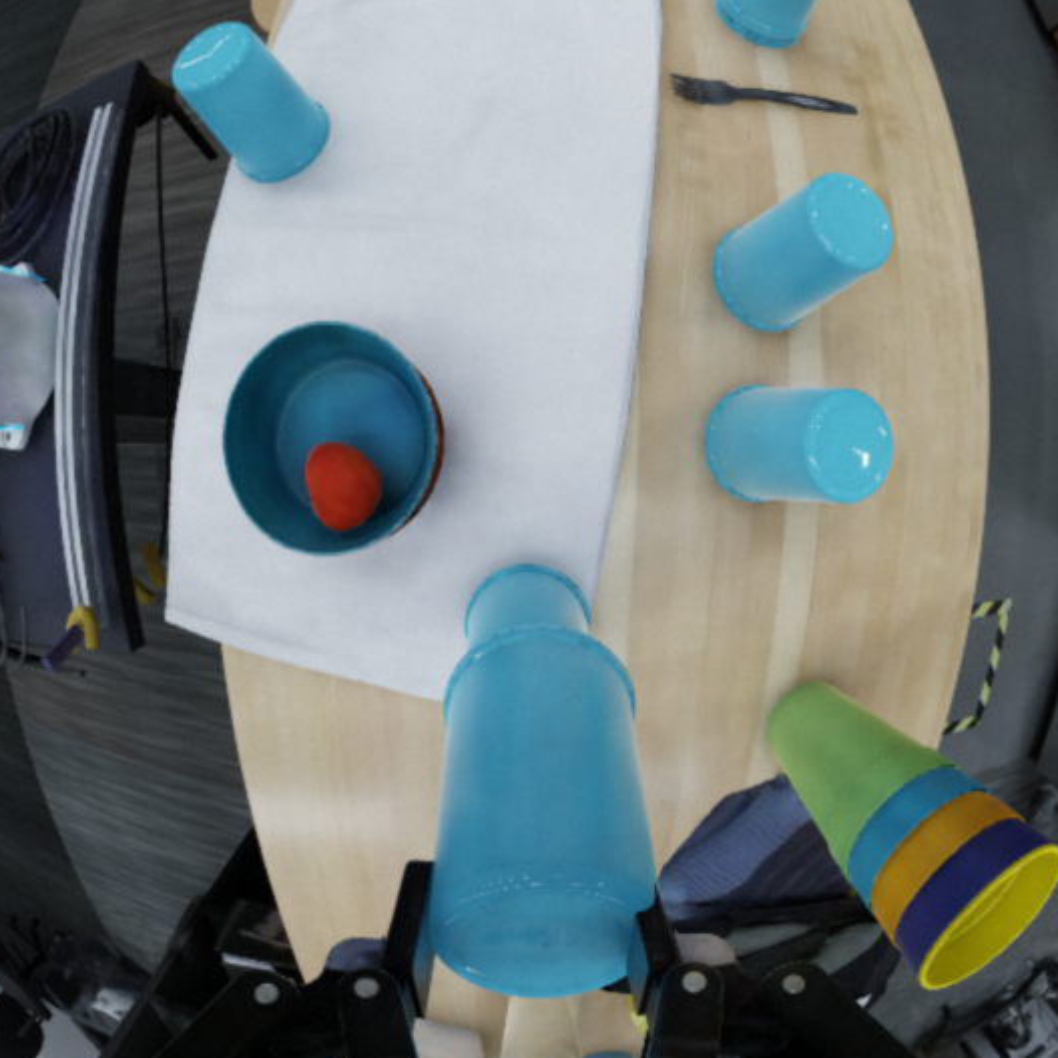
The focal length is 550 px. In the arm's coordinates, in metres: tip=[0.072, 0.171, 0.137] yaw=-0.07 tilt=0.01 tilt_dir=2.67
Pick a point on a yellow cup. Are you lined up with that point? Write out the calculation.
Yellow cup: pixel (992, 894)
Spot straight below the gripper: (526, 713)
Error right in the image ~ 0.242 m
Error up in the image ~ -0.111 m
Image right, in the arm's axes = (cos(yaw), sin(yaw)) = (cos(-0.07), sin(-0.07)) = (0.998, -0.070)
Image up, in the arm's axes = (-sin(yaw), cos(yaw)) = (0.070, 0.998)
Move = error right * image right + error up * image up = 0.242 * (0.998, -0.070) + (-0.111) * (0.070, 0.998) = (0.234, -0.128) m
New position = tip + move = (0.072, 0.171) + (0.234, -0.128) = (0.306, 0.043) m
Length of the move = sqrt(0.234**2 + (-0.128)**2) = 0.267 m
Lined up (within 0.02 m)? 0.267 >= 0.02, so no
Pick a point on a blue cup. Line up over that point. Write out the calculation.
Blue cup: pixel (286, 143)
Spot straight below the gripper: (526, 713)
Error right in the image ~ -0.155 m
Error up in the image ~ 0.312 m
Image right, in the arm's axes = (cos(yaw), sin(yaw)) = (cos(-0.07), sin(-0.07)) = (0.998, -0.070)
Image up, in the arm's axes = (-sin(yaw), cos(yaw)) = (0.070, 0.998)
Move = error right * image right + error up * image up = -0.155 * (0.998, -0.070) + 0.312 * (0.070, 0.998) = (-0.133, 0.322) m
New position = tip + move = (0.072, 0.171) + (-0.133, 0.322) = (-0.061, 0.493) m
Length of the move = sqrt((-0.133)**2 + 0.322**2) = 0.348 m
Lined up before the move (within 0.02 m)? 0.348 >= 0.02, so no
